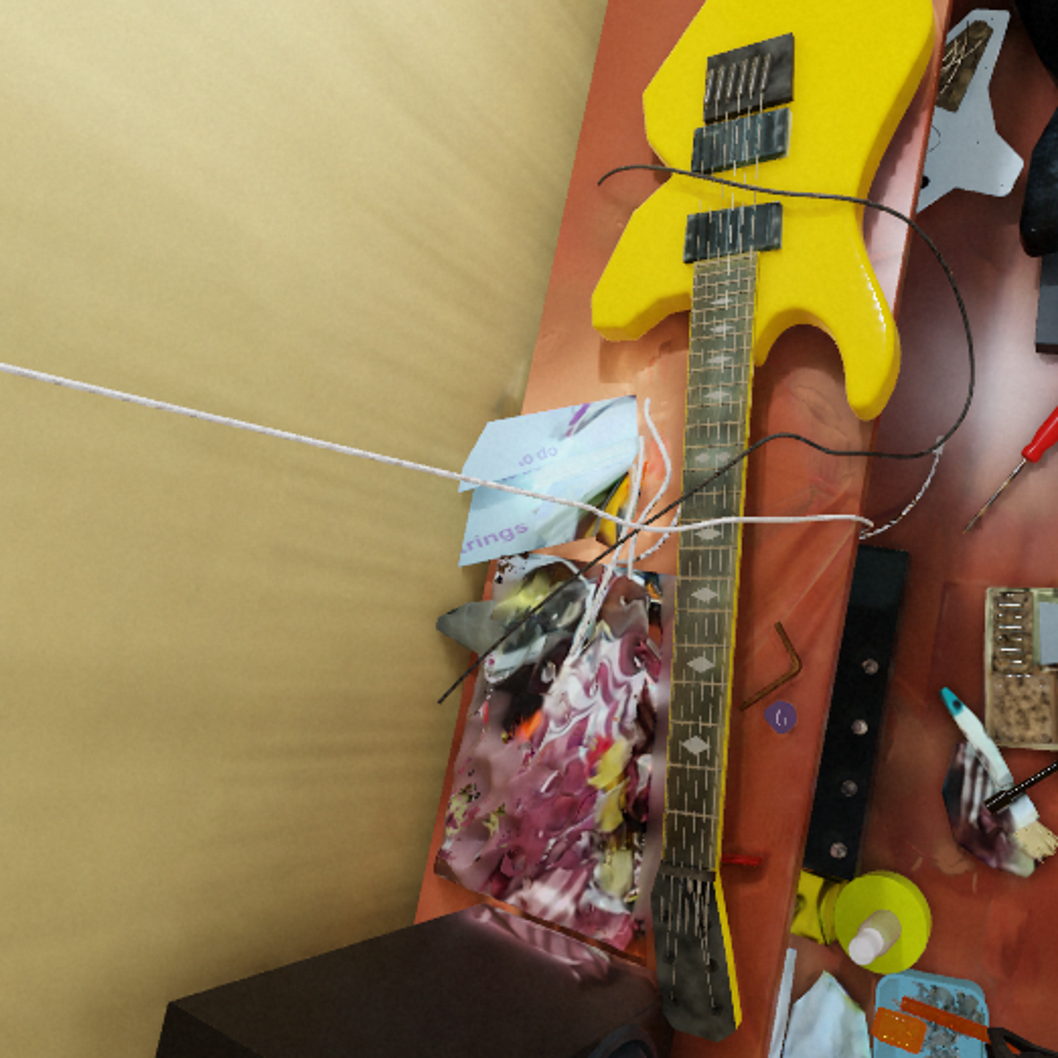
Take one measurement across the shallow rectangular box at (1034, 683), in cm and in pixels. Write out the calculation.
Physical span ≈ 15.7 cm
Opposite edges: (1034, 587), (1034, 749)
Span in pixels = 749 − 587 = 162 px
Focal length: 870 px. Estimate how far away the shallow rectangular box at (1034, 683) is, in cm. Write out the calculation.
Depth = focal length × physical span ÷ span in pixels = 870 × 15.7 ÷ 162 = 84.3 cm
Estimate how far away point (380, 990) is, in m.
0.578
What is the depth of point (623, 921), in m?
0.694
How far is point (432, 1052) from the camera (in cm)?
51.3
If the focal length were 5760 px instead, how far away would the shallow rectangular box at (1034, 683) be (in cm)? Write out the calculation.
Depth = focal length × physical span ÷ span in pixels = 5760 × 15.7 ÷ 162 = 558.2 cm
